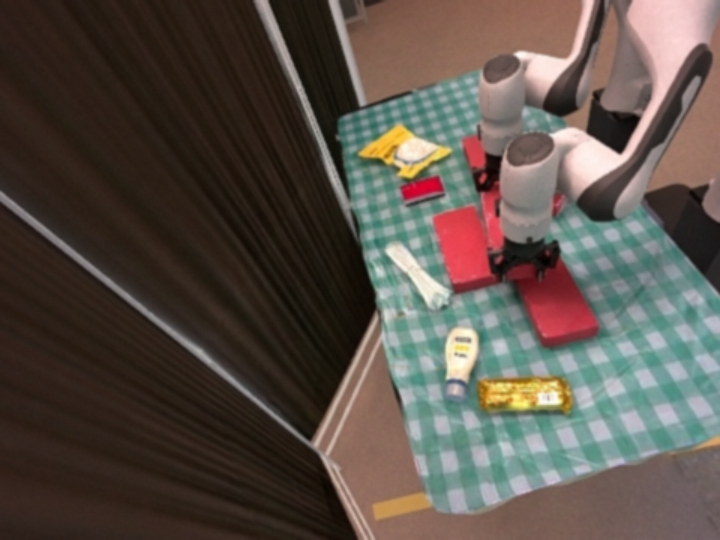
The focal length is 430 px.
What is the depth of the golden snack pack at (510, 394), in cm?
81.4
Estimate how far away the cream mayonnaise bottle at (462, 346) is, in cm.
94.9
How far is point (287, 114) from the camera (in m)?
0.99
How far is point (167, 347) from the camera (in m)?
0.73
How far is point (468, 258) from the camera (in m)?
1.03
